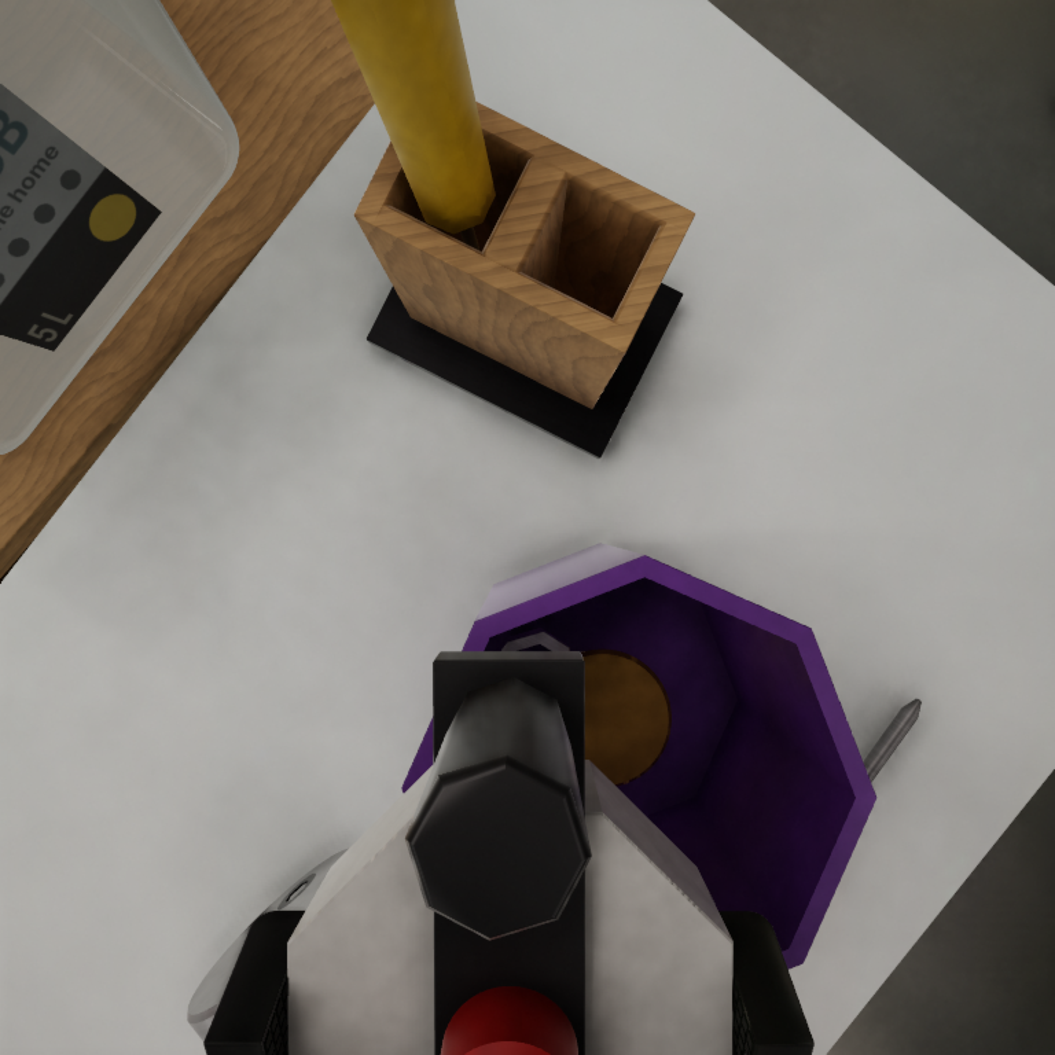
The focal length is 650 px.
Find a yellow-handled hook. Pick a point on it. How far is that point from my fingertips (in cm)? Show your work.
Where the fingertips would meet: at (512, 973), depth ≈ 9.7 cm
Yellow-handled hook: at (427, 128), depth ≈ 10.6 cm
Ahead = object depth - fingertip depth = 10.6 - 9.7 = 0.9 cm
Right of the fingertips ≈ -1.4 cm
Down from the fingertips ≈ -13.3 cm
Straight-line distance = √(ahead² + right² + down²) = √(0.9² + (-1.4)² + (-13.3)²) = 13.4 cm
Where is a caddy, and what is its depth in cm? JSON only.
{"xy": [547, 271], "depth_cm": 16.5}
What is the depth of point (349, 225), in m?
0.201
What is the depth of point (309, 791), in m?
0.202
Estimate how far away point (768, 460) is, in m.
0.202
